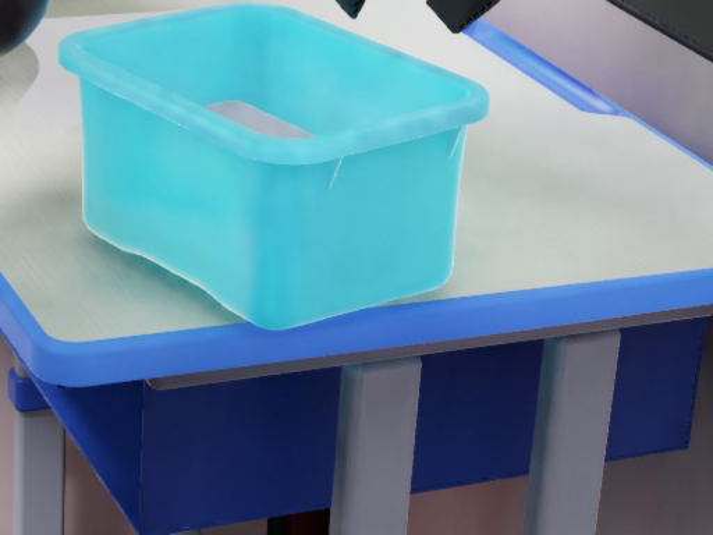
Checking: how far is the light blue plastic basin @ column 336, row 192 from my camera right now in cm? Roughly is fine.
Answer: 102
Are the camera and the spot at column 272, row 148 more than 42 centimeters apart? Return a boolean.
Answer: True
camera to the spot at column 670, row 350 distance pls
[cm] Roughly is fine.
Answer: 126
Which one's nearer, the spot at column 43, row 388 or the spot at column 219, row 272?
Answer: spot at column 219, row 272
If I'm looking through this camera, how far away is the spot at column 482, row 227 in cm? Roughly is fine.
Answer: 119
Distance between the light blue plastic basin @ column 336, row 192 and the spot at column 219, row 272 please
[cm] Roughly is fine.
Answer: 7
